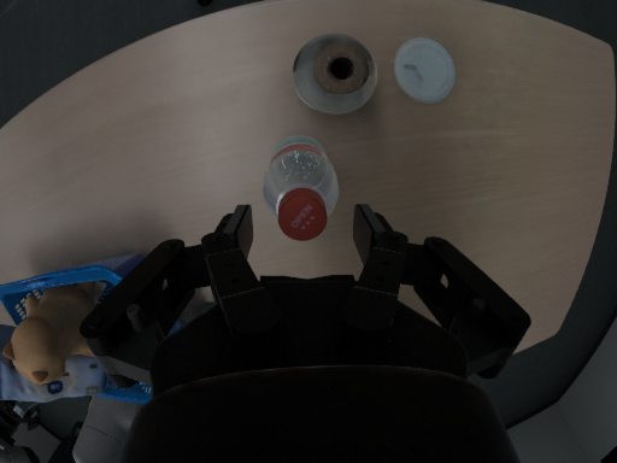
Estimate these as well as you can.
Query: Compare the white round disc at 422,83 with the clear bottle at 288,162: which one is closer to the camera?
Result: the clear bottle
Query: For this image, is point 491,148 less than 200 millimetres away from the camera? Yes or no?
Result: no
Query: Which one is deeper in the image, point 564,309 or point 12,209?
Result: point 564,309
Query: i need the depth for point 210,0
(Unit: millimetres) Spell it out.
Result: seven hundred twelve millimetres
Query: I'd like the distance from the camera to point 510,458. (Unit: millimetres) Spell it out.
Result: twenty-one millimetres
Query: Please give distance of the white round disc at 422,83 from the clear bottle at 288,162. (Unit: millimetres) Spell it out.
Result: two hundred three millimetres
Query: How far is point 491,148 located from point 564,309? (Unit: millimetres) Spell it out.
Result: five hundred twenty-six millimetres
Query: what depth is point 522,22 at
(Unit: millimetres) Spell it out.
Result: two hundred twenty-two millimetres
